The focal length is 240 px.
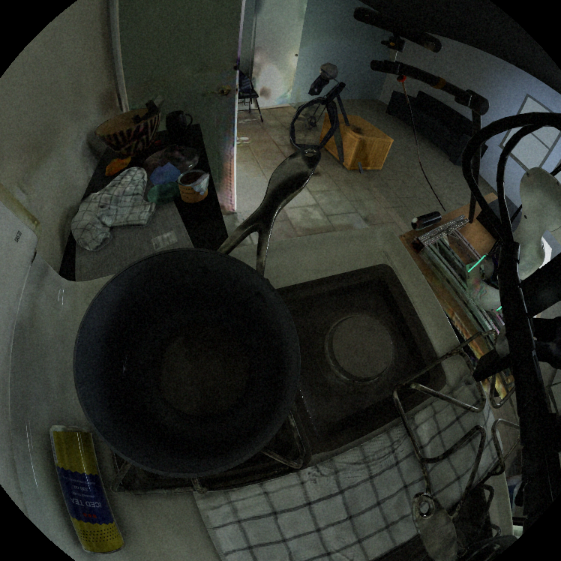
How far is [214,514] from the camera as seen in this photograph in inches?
6.03

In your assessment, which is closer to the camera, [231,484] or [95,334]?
[95,334]

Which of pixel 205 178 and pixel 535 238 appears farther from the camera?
pixel 205 178

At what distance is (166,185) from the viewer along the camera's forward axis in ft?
2.156

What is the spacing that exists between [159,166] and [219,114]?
0.649 meters

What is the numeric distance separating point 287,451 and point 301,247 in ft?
0.892

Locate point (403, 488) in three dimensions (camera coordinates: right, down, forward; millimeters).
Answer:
(144, 244, 179)

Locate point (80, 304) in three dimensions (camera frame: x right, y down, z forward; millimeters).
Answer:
(-289, 34, 262)

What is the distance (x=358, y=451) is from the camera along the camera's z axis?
0.679 feet

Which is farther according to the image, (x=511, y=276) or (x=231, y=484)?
(x=231, y=484)

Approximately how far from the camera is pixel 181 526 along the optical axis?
142mm

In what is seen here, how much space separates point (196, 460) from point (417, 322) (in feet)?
1.059

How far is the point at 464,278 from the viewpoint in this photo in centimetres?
57.5

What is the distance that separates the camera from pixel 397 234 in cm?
176.8

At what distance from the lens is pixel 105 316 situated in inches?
6.36

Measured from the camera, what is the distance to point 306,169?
22.5 cm

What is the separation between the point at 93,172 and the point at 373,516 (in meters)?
1.287
